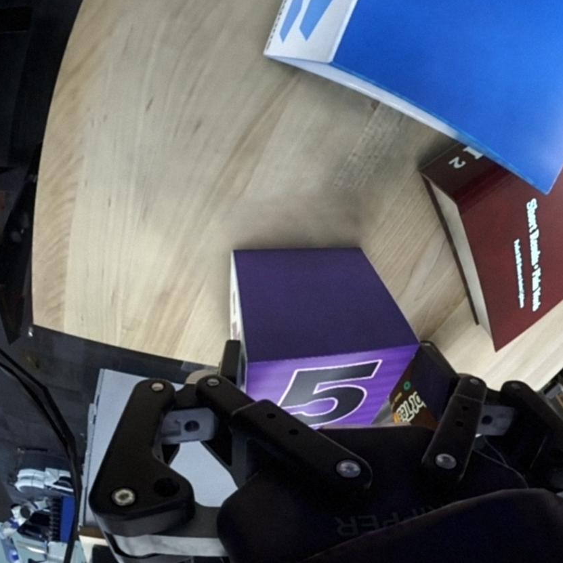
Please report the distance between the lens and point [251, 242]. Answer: 0.191 m
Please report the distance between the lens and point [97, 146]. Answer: 0.137 m
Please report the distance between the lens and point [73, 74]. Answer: 0.112 m
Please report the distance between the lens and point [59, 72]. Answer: 0.110 m
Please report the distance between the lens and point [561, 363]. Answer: 0.478 m
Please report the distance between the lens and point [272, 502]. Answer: 0.065 m
